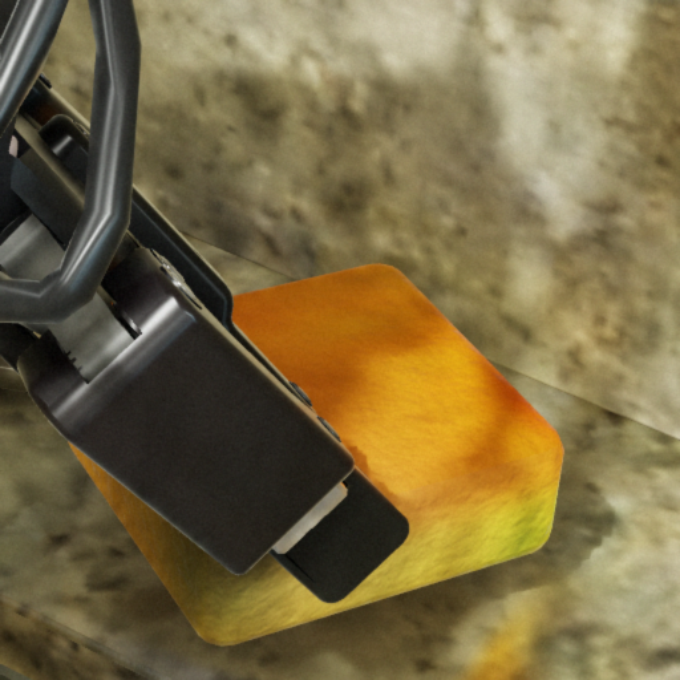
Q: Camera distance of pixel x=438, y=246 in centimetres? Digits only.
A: 52
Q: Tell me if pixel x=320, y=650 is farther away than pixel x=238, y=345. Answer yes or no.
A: yes
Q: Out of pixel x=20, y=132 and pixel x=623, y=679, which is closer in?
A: pixel x=20, y=132
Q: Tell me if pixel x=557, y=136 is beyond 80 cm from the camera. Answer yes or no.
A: no
